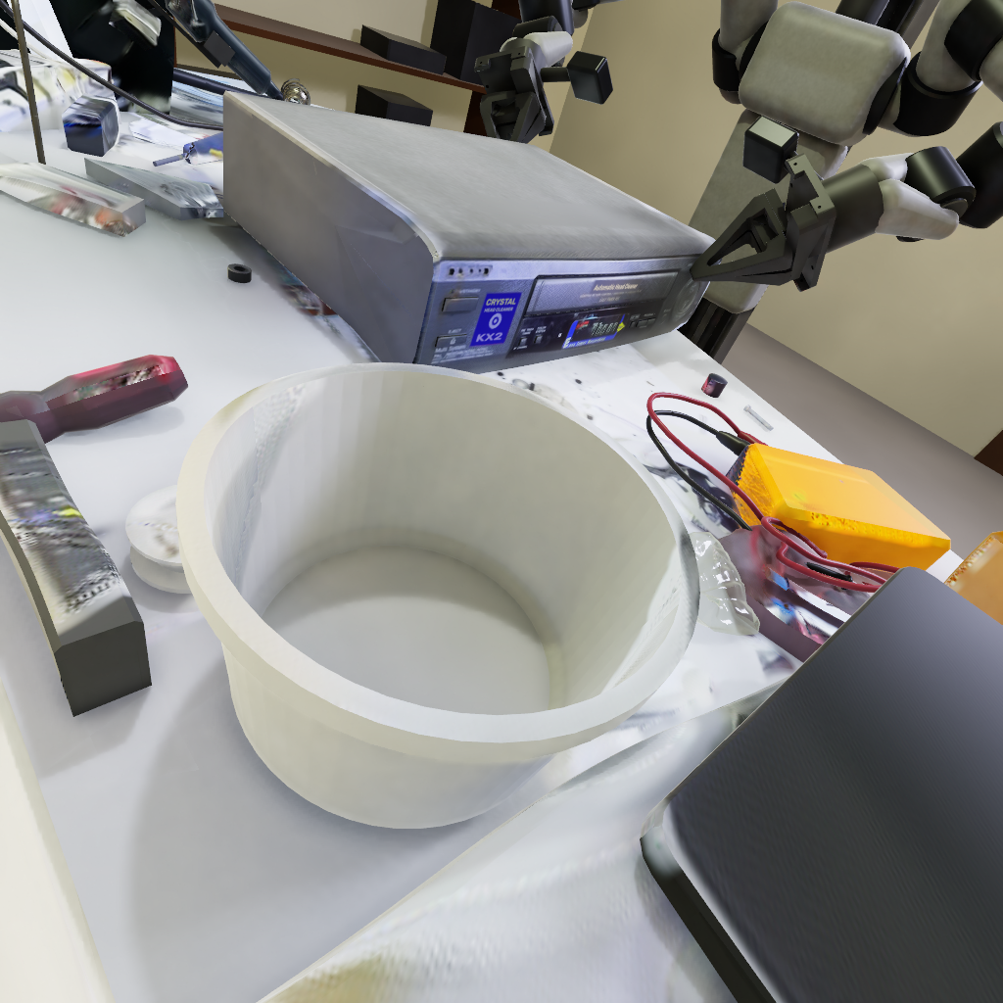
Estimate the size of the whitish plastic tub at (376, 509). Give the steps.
True span ≈ 15.1 cm
Opposite edges: (365, 363), (522, 787)
Span in the image = √((522 - 365)² + (787 - 363)²) = 452 px
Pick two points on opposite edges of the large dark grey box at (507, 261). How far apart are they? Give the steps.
True span ≈ 42.1 cm
Opposite edges: (225, 212), (702, 296)
Span in the image = √((702 - 225)² + (296 - 212)²) = 484 px
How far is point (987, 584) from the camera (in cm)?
25.6
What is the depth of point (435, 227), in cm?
33.3
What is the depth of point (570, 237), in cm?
40.6
